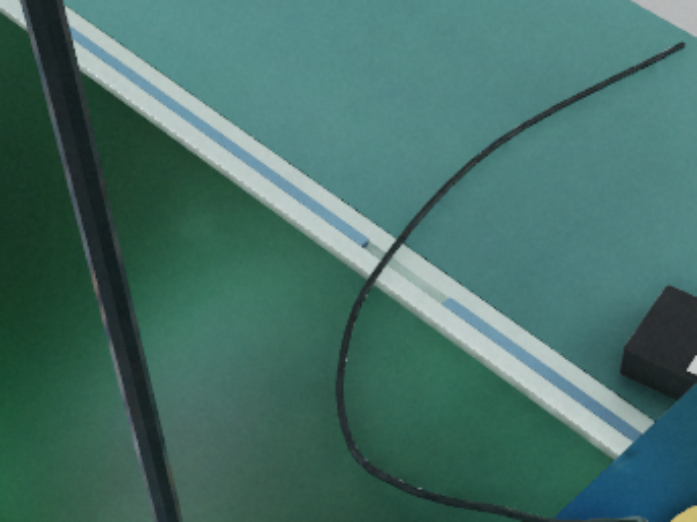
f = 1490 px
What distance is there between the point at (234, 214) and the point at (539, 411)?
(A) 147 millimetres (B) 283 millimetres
(B) 283 millimetres
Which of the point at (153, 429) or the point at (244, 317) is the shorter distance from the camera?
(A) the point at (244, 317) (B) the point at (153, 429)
(B) the point at (153, 429)
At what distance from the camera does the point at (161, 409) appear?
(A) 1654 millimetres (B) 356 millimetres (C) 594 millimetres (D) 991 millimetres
(D) 991 millimetres
